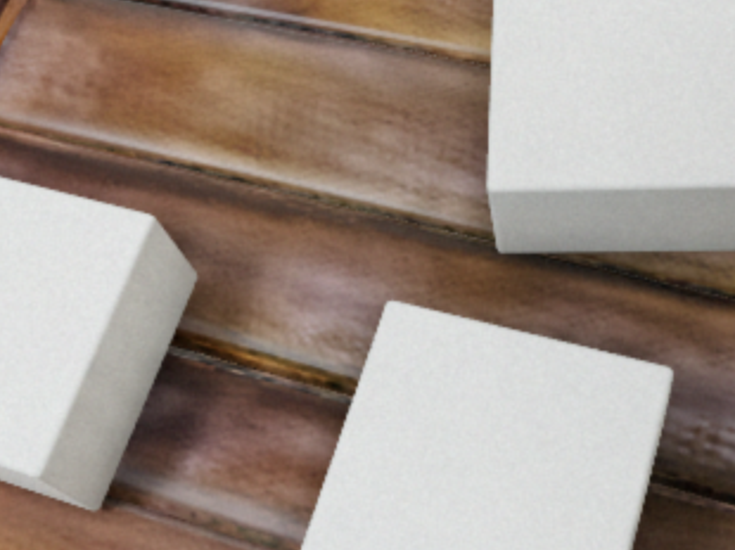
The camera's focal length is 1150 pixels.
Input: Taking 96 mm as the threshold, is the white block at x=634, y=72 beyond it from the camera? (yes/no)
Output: Yes.
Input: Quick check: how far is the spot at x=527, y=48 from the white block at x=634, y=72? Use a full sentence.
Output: The straight-line distance between the spot at x=527, y=48 and the white block at x=634, y=72 is 19 mm.
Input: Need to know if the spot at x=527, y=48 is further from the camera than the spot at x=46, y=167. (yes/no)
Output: No.
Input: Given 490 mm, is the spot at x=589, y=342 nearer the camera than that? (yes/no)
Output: Yes.
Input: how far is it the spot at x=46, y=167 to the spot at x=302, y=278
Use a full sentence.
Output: Measured in 3D, the distance from the spot at x=46, y=167 to the spot at x=302, y=278 is 64 mm.
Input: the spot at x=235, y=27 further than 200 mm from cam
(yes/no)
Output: Yes.
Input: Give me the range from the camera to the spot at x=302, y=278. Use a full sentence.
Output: The spot at x=302, y=278 lies at roughly 222 mm from the camera.
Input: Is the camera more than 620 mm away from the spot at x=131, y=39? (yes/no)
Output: No.
